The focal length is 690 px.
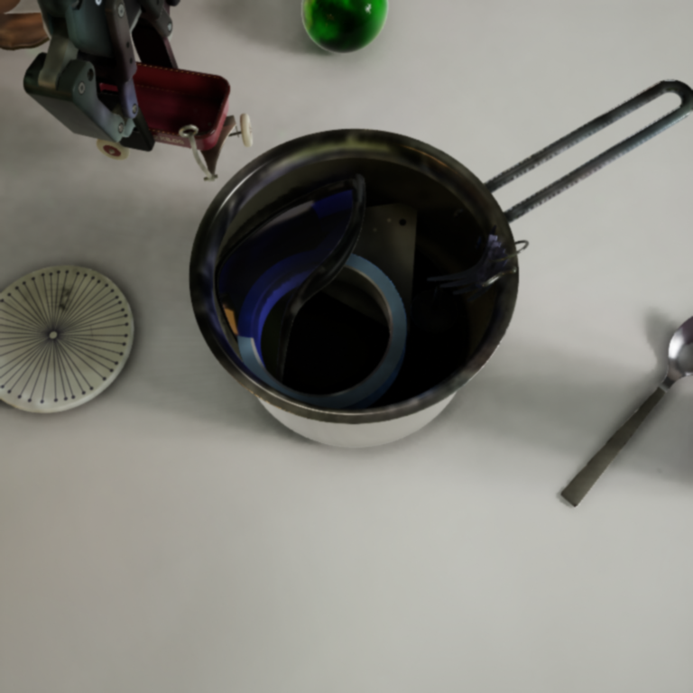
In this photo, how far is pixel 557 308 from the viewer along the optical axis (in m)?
0.47

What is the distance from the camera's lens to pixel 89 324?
461 mm

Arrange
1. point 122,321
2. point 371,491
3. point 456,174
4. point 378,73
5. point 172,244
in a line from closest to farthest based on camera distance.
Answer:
point 456,174
point 371,491
point 122,321
point 172,244
point 378,73

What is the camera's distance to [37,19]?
0.52 m

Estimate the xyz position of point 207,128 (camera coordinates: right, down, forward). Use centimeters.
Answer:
(-9.0, -14.1, 44.8)

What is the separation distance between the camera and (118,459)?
1.435 feet

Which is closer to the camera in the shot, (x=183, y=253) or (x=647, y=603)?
(x=647, y=603)

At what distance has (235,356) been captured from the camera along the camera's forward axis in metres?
0.35

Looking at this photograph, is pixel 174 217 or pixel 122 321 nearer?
pixel 122 321

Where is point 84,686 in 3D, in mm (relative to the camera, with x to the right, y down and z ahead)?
(-148, 192, 391)

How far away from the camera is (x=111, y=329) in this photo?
46.0 cm

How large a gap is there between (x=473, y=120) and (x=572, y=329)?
0.18m

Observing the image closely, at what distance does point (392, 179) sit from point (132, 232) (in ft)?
0.65

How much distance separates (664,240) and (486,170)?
0.438 ft

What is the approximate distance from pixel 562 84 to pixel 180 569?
445 millimetres

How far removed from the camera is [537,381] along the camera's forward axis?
450 mm

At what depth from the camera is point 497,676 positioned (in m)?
0.39

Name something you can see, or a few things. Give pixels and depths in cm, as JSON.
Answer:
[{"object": "silver pot", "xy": [444, 203], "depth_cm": 40.8}, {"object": "spoon", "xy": [681, 356], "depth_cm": 45.2}, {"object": "round white coaster", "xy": [78, 354], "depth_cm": 45.4}, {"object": "red trolley", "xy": [175, 106], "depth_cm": 45.5}]
